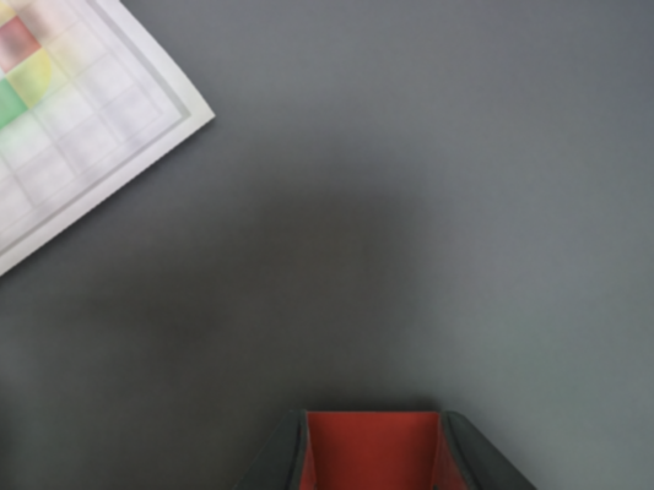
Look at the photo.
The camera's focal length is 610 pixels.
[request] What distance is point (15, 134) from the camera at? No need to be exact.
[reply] about 12 centimetres
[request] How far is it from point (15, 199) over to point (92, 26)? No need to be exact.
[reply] about 4 centimetres
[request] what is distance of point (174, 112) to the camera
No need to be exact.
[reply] about 12 centimetres
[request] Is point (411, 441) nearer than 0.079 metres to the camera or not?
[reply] no
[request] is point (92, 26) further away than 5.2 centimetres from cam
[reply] yes
